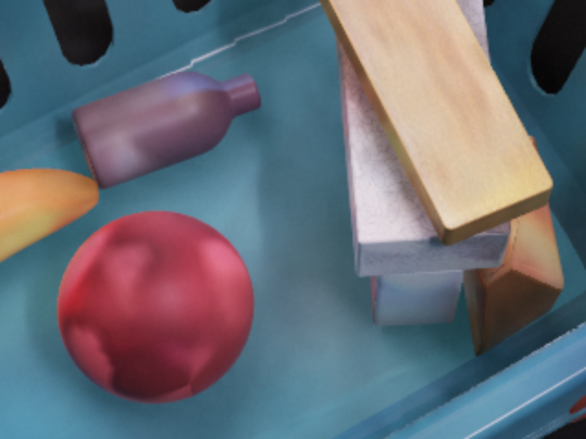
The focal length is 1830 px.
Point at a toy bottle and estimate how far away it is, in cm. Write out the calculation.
Location: (157, 112)
Edge pixels: (82, 151), (257, 88)
Size in pixels = √((257 − 82)² + (151 − 88)²) = 186 px
Physical size ≈ 4.6 cm
Distance = focal length × physical size ÷ size in pixels = 1830 × 4.6 ÷ 186 = 45.3 cm
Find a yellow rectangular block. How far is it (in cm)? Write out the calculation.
Location: (452, 85)
Edge pixels: (369, 102), (480, 46)
Size in pixels = √((480 − 369)² + (102 − 46)²) = 124 px
Physical size ≈ 2.7 cm
Distance = focal length × physical size ÷ size in pixels = 1830 × 2.7 ÷ 124 = 39.8 cm
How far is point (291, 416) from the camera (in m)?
0.44
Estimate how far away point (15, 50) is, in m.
0.44
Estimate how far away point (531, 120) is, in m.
0.46
